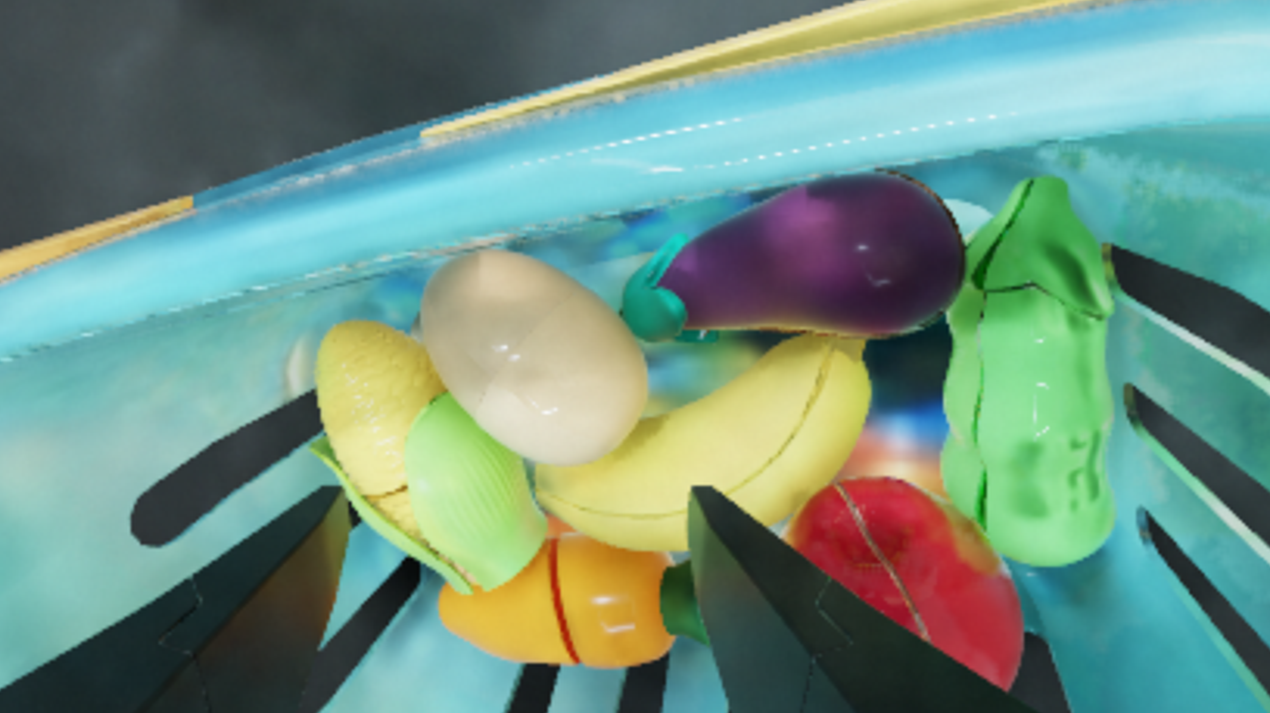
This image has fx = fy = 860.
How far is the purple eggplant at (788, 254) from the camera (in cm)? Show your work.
True size ≈ 6.5 cm
Opposite edges: (651, 257), (964, 252)
Size in the image = √((964 − 651)² + (257 − 252)²) = 313 px
Depth = focal length × true size ÷ size in the image = 860 × 6.5 ÷ 313 = 17.9 cm
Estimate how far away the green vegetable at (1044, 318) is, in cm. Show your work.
True size ≈ 7.9 cm
Opposite edges: (1042, 174), (1048, 566)
Size in the image = √((1048 − 1042)² + (566 − 174)²) = 392 px
Depth = focal length × true size ÷ size in the image = 860 × 7.9 ÷ 392 = 17.3 cm
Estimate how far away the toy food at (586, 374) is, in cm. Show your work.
True size ≈ 3.9 cm
Opposite edges: (510, 451), (631, 330)
Size in the image = √((631 − 510)² + (451 − 330)²) = 171 px
Depth = focal length × true size ÷ size in the image = 860 × 3.9 ÷ 171 = 19.6 cm
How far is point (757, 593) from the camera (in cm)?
11.3
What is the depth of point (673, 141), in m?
0.076
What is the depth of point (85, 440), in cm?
17.6
